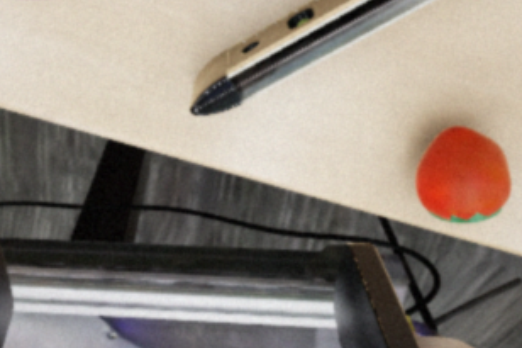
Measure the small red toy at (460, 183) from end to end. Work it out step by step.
Actual size ≈ 4.7 cm
Endpoints: (443, 220), (485, 135)
Size in the image = √((485 − 443)² + (220 − 135)²) = 95 px
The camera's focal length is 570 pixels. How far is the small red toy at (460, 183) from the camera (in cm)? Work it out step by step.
Distance = focal length × actual size / size in the image = 570 × 4.7 / 95 = 28.2 cm
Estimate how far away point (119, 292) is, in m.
0.421
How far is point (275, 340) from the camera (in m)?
0.468
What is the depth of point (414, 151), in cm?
31.4
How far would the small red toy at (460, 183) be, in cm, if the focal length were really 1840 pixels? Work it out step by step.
Distance = focal length × actual size / size in the image = 1840 × 4.7 / 95 = 91.0 cm
